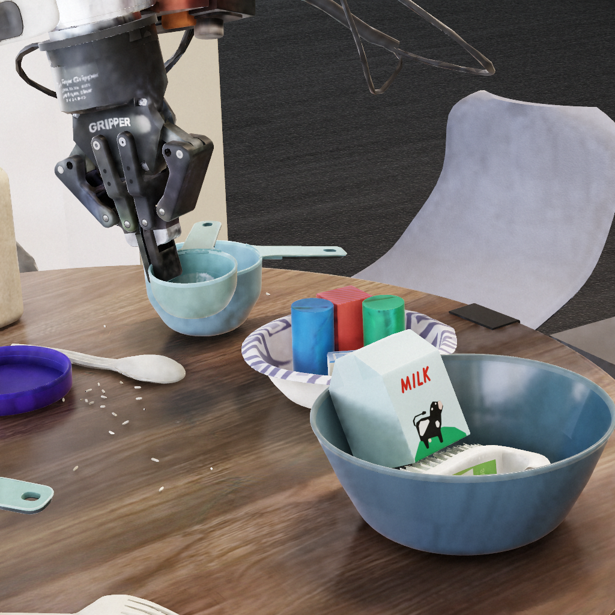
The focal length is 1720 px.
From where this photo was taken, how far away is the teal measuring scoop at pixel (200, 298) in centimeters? 114.7
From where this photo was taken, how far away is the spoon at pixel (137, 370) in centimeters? 122.8
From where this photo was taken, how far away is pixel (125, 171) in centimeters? 115.1
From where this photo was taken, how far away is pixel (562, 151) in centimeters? 290.9
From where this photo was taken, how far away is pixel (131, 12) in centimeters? 111.1
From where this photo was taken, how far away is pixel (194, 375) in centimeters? 123.6
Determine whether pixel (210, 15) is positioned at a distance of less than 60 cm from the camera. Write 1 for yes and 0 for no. 0
